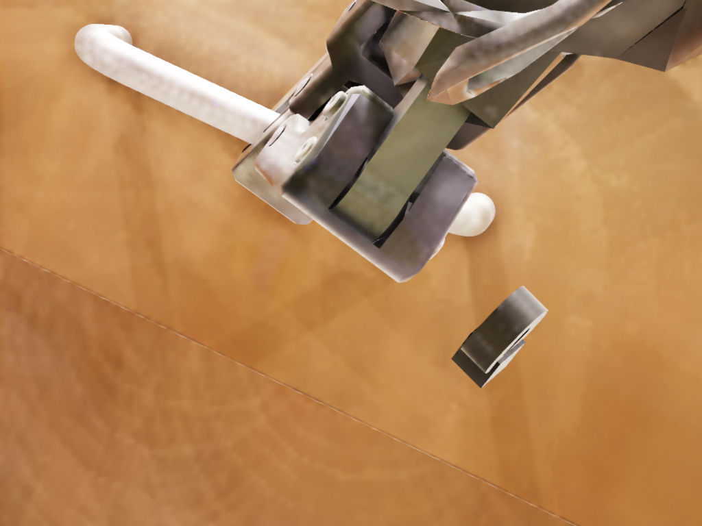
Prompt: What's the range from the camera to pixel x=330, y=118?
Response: Pixel x=330, y=118 appears at a camera distance of 0.291 m.

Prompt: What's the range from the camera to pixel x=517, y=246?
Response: Pixel x=517, y=246 appears at a camera distance of 0.410 m.

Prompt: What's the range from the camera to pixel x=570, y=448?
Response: Pixel x=570, y=448 appears at a camera distance of 0.413 m.

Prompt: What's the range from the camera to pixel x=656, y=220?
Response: Pixel x=656, y=220 appears at a camera distance of 0.404 m.

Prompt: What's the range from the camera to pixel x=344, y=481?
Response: Pixel x=344, y=481 appears at a camera distance of 0.730 m.

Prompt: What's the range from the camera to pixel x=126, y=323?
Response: Pixel x=126, y=323 appears at a camera distance of 0.736 m.

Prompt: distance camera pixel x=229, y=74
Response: Seen from the camera, pixel x=229, y=74 lies at a depth of 0.415 m.

